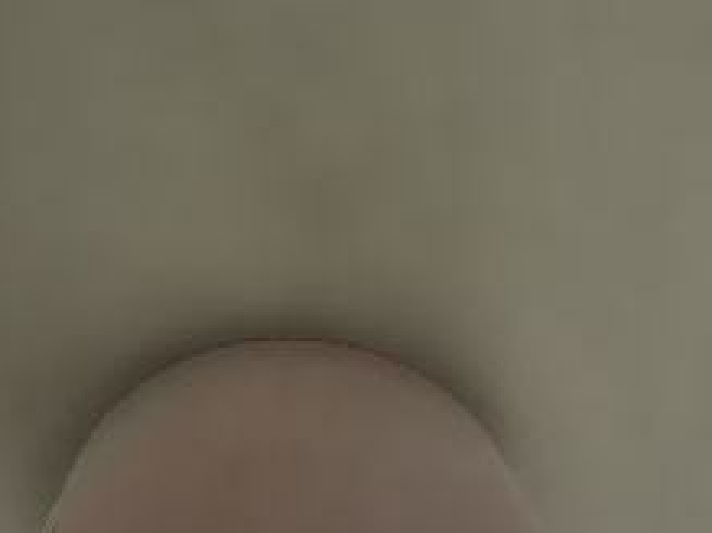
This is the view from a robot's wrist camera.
Prompt: Where along the depth axis is the surface at <339, 437>, counting from the camera?
Options: 2.2 in | 1.3 in | 3.8 in
Response: 3.8 in

Prompt: Along the viewing direction, how far away is the surface at <300, 430>?
Options: 11.5 in | 3.8 in | 6.6 in
Response: 3.8 in

Prompt: What distance separates the surface at <212, 446> from the camera?
Options: 3.7 in | 2.0 in | 6.8 in
Response: 3.7 in

